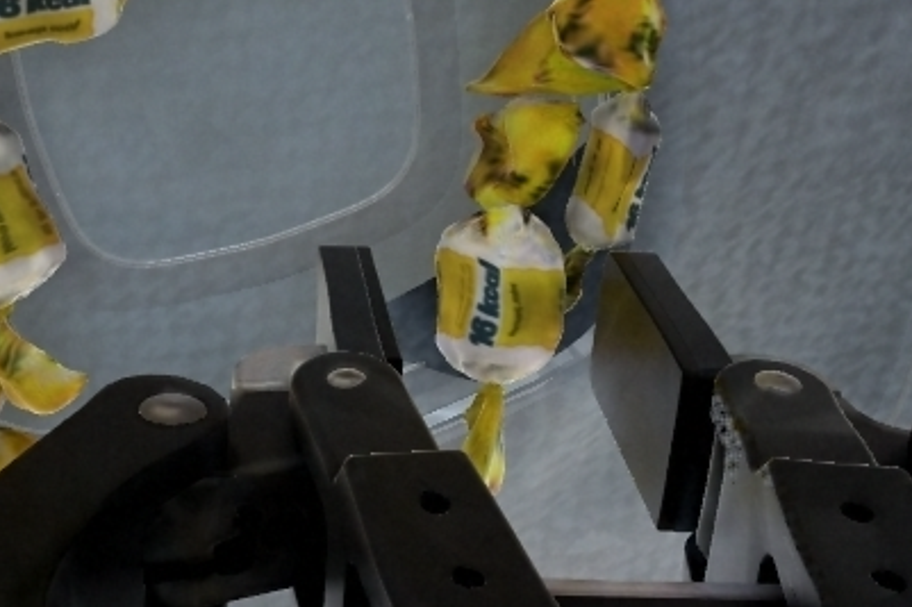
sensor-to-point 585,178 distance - 0.18 m
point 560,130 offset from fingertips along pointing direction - 0.01 m
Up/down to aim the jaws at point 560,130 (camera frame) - up
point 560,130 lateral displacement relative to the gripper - right: 0.01 m
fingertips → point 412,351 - 0.02 m
